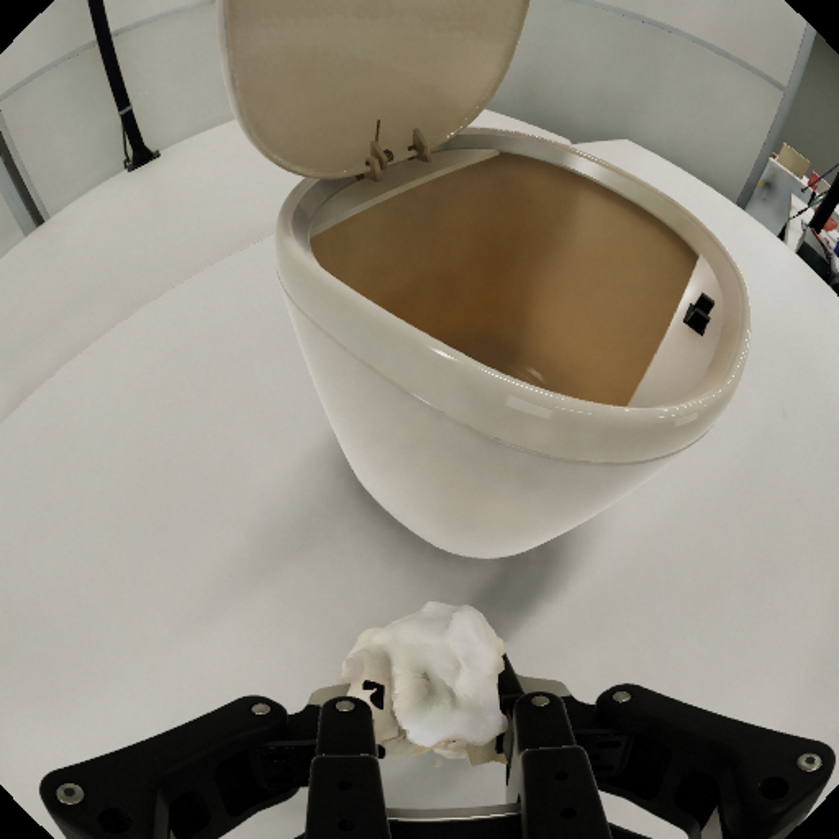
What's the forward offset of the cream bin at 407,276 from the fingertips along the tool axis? 47 mm
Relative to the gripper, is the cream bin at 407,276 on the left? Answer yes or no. yes
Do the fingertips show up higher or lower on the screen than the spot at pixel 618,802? higher
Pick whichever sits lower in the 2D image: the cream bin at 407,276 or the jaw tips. the jaw tips
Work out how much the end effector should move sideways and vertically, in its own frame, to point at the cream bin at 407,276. 11 mm left / 160 mm up
